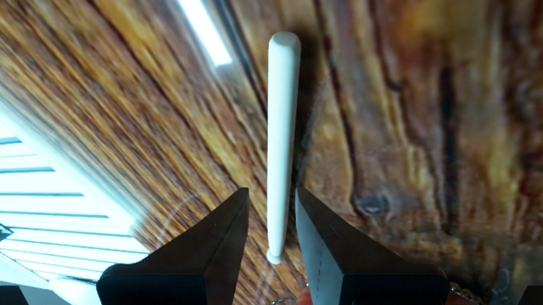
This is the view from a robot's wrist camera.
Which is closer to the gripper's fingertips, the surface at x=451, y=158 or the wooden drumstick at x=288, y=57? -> the wooden drumstick
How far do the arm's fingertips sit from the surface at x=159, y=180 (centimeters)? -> about 17.0 centimeters
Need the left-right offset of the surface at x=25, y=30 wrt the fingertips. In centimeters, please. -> left: 14.4 centimeters
